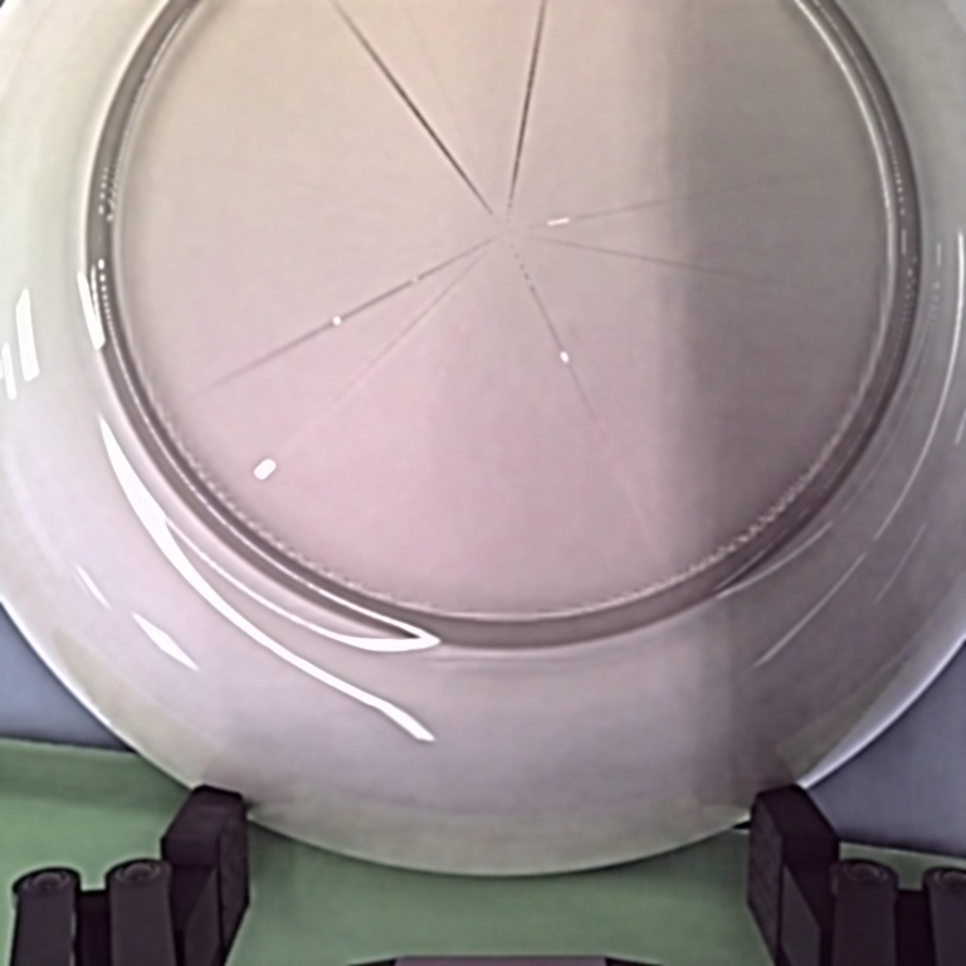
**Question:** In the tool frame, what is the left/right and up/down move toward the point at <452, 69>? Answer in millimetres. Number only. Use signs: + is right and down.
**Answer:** -6, -107

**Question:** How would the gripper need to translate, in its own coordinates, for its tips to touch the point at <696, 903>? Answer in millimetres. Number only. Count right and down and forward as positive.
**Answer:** 30, 13, 7

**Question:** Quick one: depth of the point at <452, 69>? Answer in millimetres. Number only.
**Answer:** 158

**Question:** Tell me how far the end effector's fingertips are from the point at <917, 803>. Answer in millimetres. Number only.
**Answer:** 72

